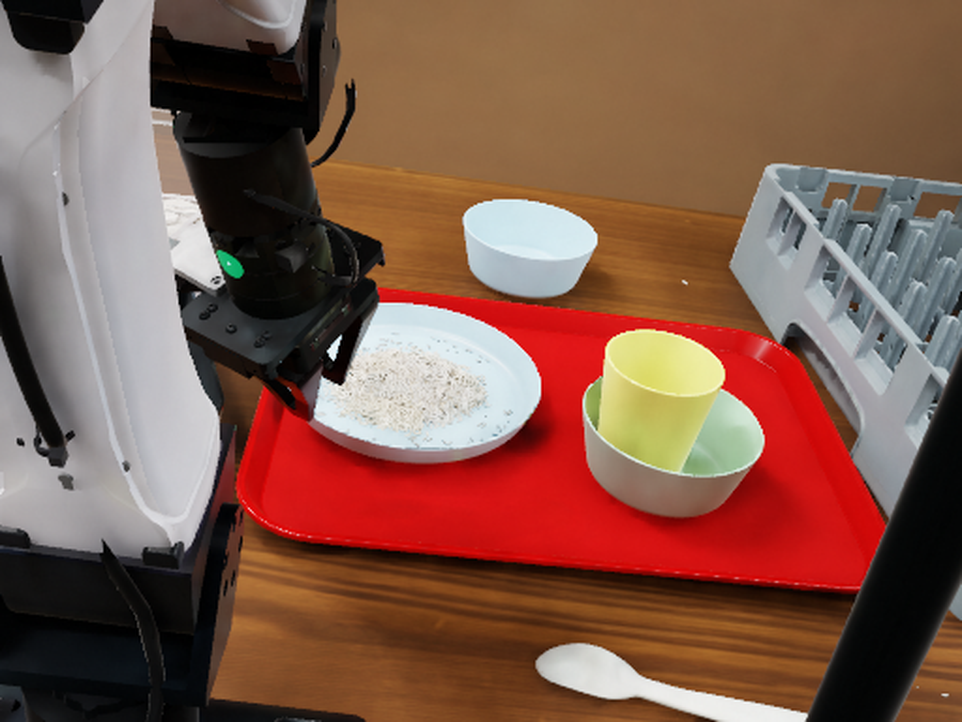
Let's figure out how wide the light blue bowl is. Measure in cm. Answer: Around 11.5 centimeters, I'd say.
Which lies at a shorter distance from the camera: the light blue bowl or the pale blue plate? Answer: The pale blue plate.
